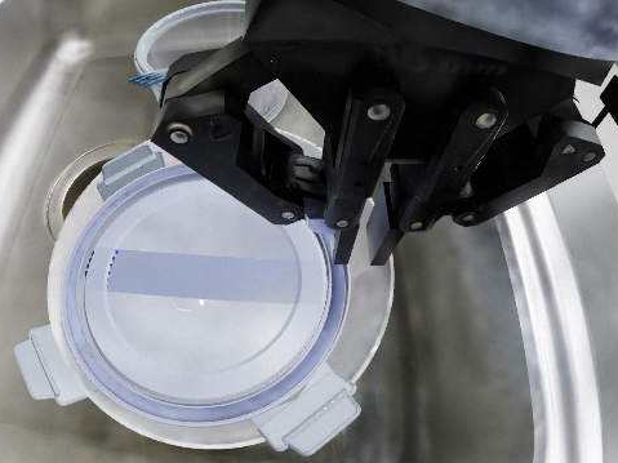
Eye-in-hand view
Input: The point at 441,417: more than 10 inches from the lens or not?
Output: Nope.
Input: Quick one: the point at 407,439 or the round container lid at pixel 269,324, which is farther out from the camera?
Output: The point at 407,439.
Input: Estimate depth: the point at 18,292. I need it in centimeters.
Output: Around 23.3 centimeters.
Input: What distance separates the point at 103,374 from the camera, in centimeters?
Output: Around 14.1 centimeters.
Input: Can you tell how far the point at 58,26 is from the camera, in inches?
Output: Around 13.1 inches.
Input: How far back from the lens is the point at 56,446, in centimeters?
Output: Around 18.1 centimeters.
